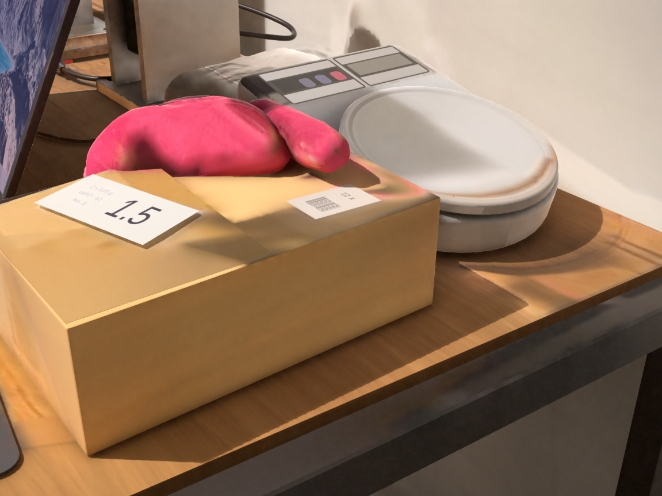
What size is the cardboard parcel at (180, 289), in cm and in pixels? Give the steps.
True size ≈ 22.7 cm
Edge pixels: (2, 338), (438, 219)
Size in the image = √((438 − 2)² + (338 − 219)²) = 452 px
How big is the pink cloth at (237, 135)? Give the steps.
True size ≈ 13.5 cm
Edge pixels: (96, 138), (340, 133)
Size in the image = √((340 − 96)² + (138 − 133)²) = 244 px
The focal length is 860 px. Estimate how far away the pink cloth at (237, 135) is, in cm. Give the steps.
Depth = focal length × true size / size in the image = 860 × 13.5 / 244 = 47.6 cm
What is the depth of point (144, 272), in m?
0.38
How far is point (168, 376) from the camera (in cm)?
38.1
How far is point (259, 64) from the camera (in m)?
0.71
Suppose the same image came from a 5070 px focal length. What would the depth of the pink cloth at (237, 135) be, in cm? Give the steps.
Depth = focal length × true size / size in the image = 5070 × 13.5 / 244 = 280.5 cm
